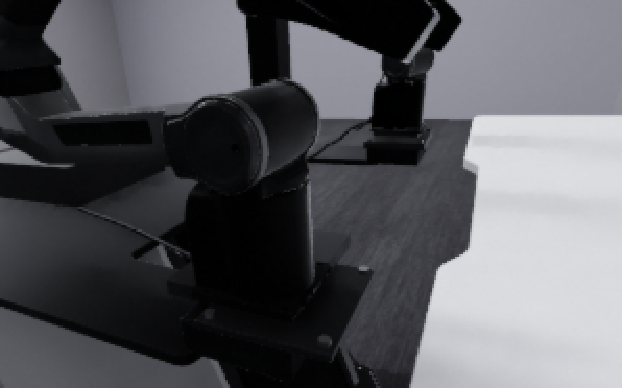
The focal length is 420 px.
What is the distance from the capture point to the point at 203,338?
12.17 inches

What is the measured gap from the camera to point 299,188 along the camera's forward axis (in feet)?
0.962

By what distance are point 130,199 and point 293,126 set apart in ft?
1.649

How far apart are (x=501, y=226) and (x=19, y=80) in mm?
512

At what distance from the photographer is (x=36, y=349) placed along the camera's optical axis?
602mm

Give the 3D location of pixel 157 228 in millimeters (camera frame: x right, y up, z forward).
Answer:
(-222, -52, 562)

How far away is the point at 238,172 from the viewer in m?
0.257

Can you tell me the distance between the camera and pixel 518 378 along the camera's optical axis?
0.860ft

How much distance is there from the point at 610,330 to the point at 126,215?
0.583 metres

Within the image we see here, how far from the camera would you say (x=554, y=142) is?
32.59 inches

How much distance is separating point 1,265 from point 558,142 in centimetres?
91.0

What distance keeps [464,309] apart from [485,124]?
2.548 ft

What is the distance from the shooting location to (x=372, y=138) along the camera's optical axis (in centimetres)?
86.7

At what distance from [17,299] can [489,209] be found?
54.0 cm

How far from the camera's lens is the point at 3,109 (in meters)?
0.351

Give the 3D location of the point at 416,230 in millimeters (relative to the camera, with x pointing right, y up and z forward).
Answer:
(526, -217, 2279)

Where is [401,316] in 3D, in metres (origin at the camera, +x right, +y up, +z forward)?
(0.317, -0.467, 1.550)

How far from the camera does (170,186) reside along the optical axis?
745mm
